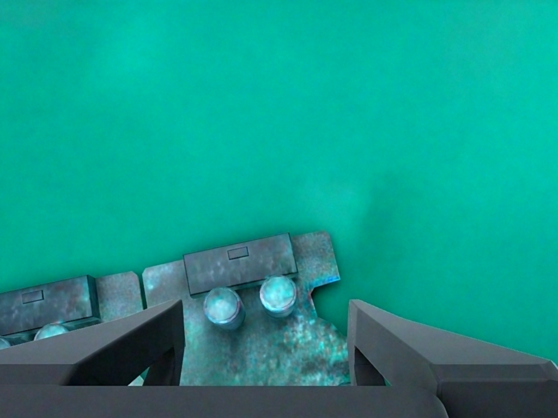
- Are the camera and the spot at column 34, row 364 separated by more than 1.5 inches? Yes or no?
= yes
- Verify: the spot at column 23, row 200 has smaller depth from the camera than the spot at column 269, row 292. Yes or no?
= no
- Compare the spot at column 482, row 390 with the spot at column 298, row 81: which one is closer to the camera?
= spot at column 482, row 390
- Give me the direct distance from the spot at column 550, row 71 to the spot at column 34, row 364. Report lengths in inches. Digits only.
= 7.4
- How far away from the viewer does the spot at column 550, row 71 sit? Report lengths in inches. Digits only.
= 8.2
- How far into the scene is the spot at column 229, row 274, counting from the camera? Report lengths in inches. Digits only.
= 7.1
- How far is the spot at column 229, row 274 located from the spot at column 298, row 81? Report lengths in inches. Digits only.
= 2.8
